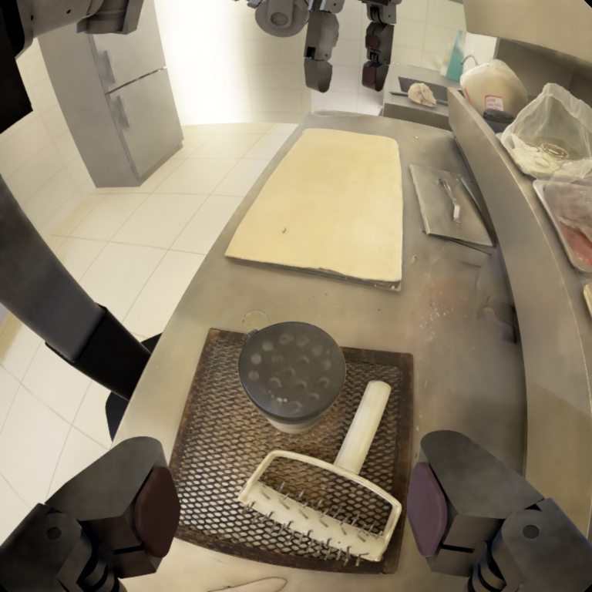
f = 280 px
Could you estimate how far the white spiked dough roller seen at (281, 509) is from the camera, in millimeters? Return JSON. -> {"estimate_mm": 188}
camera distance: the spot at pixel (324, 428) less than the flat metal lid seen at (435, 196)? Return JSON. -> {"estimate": true}
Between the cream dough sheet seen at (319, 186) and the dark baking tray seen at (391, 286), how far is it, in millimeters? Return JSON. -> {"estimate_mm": 244}
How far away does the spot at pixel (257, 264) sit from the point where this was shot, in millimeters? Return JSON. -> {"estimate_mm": 394}
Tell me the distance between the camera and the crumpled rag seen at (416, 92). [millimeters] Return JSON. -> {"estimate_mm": 879}
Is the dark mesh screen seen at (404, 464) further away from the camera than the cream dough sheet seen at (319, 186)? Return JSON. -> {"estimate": false}
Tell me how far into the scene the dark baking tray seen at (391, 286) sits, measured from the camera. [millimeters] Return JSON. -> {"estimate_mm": 360}
